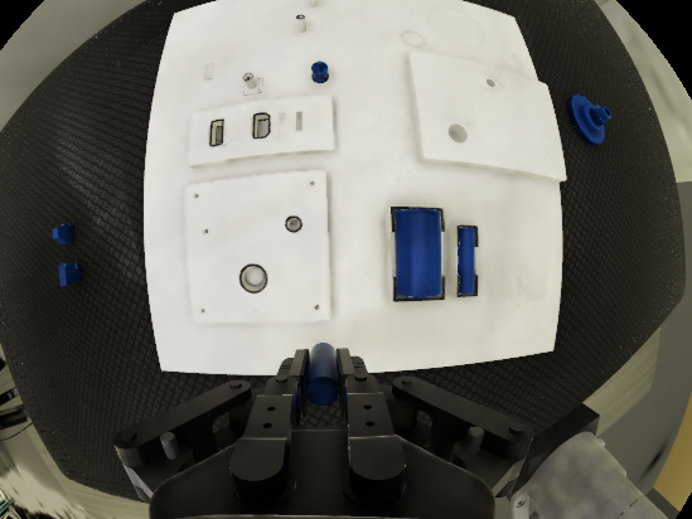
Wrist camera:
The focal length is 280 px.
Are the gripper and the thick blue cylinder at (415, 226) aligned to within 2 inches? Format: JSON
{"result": false}
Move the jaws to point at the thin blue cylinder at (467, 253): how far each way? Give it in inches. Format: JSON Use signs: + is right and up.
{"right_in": 4.2, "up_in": 2.5}
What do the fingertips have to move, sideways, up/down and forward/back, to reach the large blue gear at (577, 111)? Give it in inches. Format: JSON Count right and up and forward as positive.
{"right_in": 10.8, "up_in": 9.2, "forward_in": 2.4}
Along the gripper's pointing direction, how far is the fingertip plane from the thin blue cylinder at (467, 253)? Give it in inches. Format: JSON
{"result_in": 2.1}
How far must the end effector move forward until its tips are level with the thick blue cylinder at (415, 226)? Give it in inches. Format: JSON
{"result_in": 1.5}
